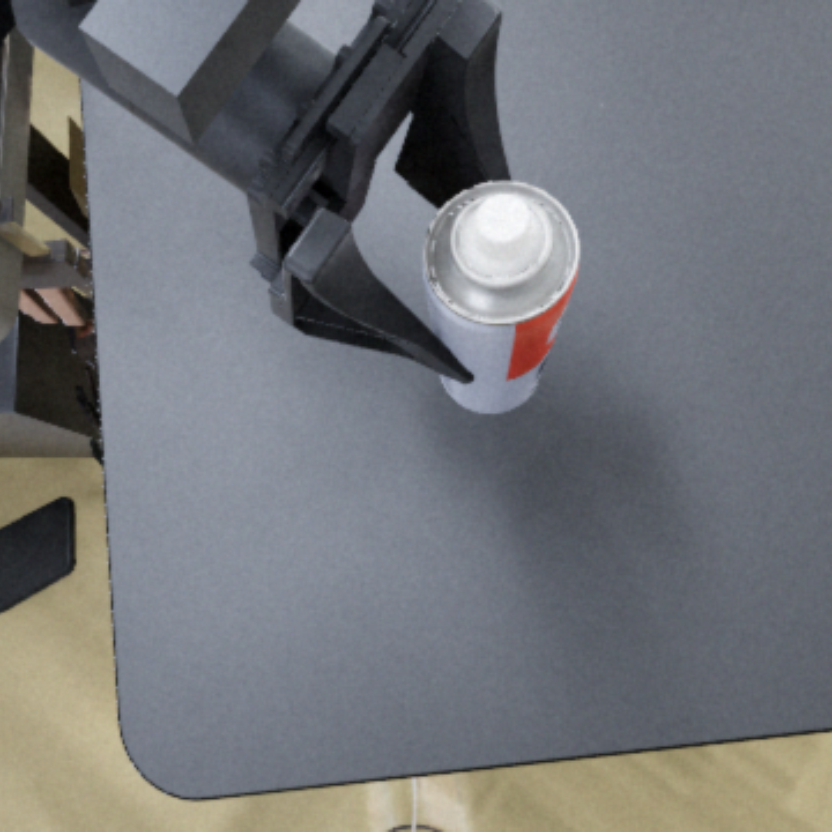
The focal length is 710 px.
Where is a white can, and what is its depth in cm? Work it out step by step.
Pixel: (479, 278)
Opposite edges: (428, 296), (570, 296)
Span in the image = 570 - 428 = 142 px
Physical span ~ 4.7 cm
Distance from the camera = focal length * physical span / span in the image = 710 * 4.7 / 142 = 23.5 cm
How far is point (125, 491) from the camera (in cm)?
44.7
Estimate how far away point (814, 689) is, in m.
0.360
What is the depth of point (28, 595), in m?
1.206
